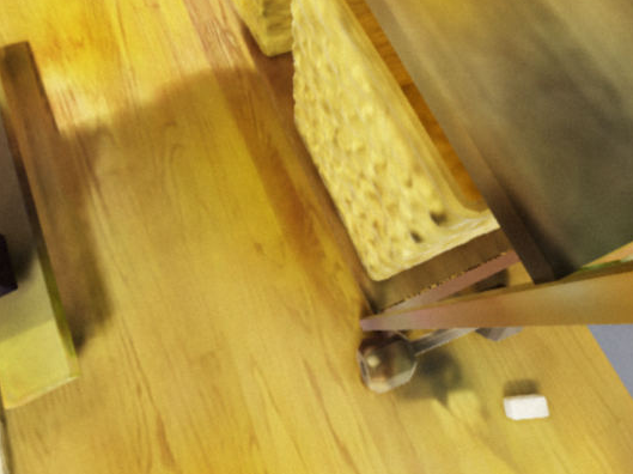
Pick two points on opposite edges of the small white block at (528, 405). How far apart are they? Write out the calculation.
Physical size ≈ 6.0 cm
Edge pixels: (505, 408), (546, 404)
Size in pixels = √((546 − 505)² + (408 − 404)²) = 41 px
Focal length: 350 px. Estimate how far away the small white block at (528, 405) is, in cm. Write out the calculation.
Depth = focal length × physical size ÷ size in pixels = 350 × 6.0 ÷ 41 = 51.2 cm
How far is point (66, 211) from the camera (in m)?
0.590
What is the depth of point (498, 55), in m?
0.178
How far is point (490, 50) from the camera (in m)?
0.179
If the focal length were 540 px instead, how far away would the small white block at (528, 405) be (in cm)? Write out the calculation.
Depth = focal length × physical size ÷ size in pixels = 540 × 6.0 ÷ 41 = 79.0 cm
